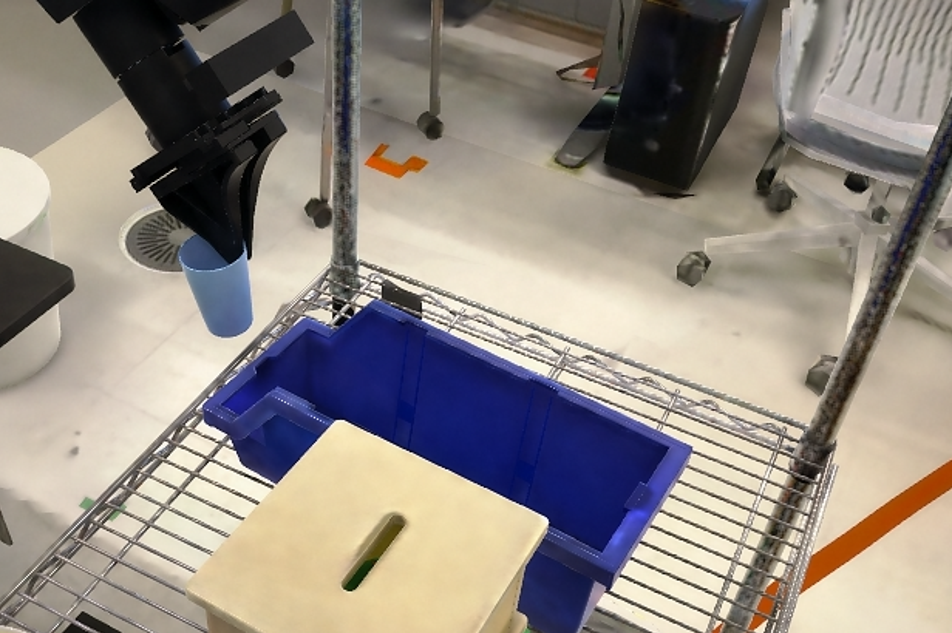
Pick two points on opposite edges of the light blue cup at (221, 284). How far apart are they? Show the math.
Actual span ≈ 4.4 cm
Endpoints: (190, 288), (250, 282)
Span in pixels = √((250 - 190)² + (288 - 282)²) = 60 px
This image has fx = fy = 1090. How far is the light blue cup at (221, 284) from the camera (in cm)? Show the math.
Distance = focal length × actual span / span in pixels = 1090 × 4.4 / 60 = 79.9 cm
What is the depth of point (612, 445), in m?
0.835
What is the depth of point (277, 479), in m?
0.910
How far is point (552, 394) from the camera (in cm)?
84.2
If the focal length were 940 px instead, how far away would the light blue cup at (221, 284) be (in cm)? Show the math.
Distance = focal length × actual span / span in pixels = 940 × 4.4 / 60 = 68.9 cm
